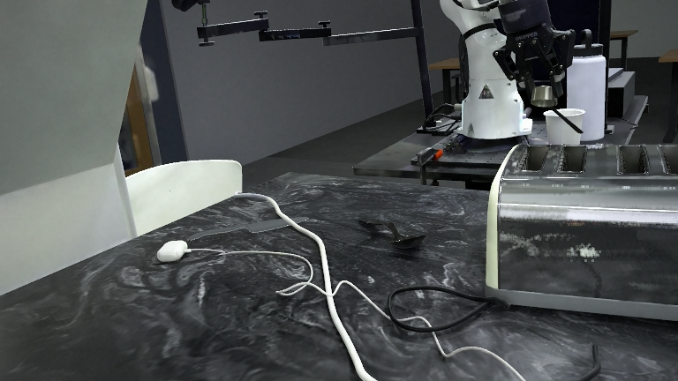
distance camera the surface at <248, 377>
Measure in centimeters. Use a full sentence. From the viewpoint of this photo, the surface at <248, 377> is 68.3 cm away.
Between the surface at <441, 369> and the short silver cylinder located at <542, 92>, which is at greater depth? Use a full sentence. Between the surface at <441, 369> and the short silver cylinder located at <542, 92>, the more distant from the lens is the short silver cylinder located at <542, 92>.
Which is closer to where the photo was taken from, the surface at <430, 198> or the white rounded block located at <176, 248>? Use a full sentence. Between the white rounded block located at <176, 248> and the surface at <430, 198>, the nearer to the camera turns out to be the white rounded block located at <176, 248>.
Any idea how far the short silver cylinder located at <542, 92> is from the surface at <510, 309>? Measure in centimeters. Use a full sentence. Measured in 3D, the distance from the short silver cylinder located at <542, 92> to the surface at <510, 309> is 39.4 cm.
